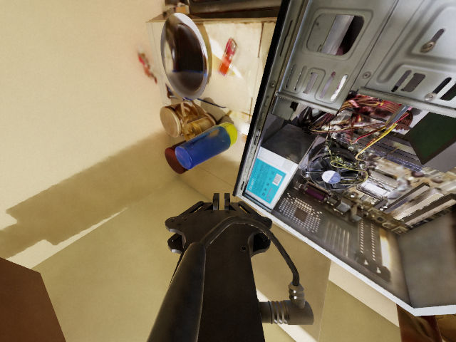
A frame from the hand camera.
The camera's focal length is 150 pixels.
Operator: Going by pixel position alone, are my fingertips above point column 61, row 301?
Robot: Yes.
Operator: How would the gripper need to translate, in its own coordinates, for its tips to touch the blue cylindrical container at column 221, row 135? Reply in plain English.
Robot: Go 1.2 centimetres left, 7.6 centimetres up and 25.8 centimetres forward.
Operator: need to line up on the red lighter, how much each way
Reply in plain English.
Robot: Move 0.7 centimetres right and 26.5 centimetres up.
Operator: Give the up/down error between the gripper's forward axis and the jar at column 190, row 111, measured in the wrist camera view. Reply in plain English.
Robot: Shift 15.9 centimetres up to line up.
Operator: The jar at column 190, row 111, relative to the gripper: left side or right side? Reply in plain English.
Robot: Going by the photo, left.
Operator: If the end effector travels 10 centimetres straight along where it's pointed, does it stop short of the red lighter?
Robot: Yes
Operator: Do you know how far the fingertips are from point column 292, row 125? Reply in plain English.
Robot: Around 27.4 centimetres, I'd say.
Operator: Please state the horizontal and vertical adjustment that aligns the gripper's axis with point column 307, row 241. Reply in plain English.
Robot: Jog 16.6 centimetres right and 12.5 centimetres down.
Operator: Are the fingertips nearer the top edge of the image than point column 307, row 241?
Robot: Yes.
